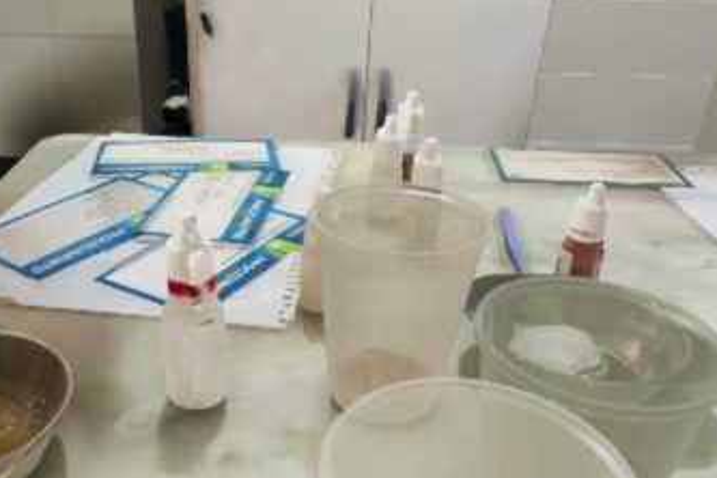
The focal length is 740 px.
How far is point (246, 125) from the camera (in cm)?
177.9
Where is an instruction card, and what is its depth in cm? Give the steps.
Pixel: (612, 169)
Opposite edges: (495, 164), (678, 170)
Span in pixels = √((678 - 495)² + (170 - 164)²) = 183 px
Physical span ≈ 13.9 cm
Distance = focal length · physical span / span in pixels = 740 · 13.9 / 183 = 56.2 cm
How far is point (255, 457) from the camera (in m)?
0.290
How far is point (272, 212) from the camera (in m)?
0.488
